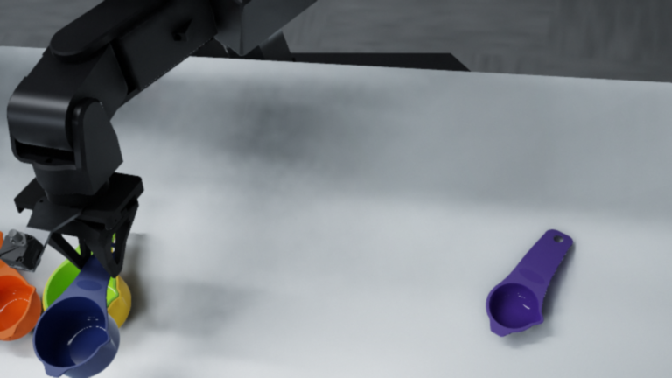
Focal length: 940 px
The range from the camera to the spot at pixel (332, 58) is 175 cm.
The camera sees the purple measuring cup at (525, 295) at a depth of 94 cm.
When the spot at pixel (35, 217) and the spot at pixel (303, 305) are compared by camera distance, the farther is the spot at pixel (303, 305).
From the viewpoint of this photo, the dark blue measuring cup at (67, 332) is 93 cm away.
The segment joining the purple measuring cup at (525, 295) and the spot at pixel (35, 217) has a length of 48 cm.
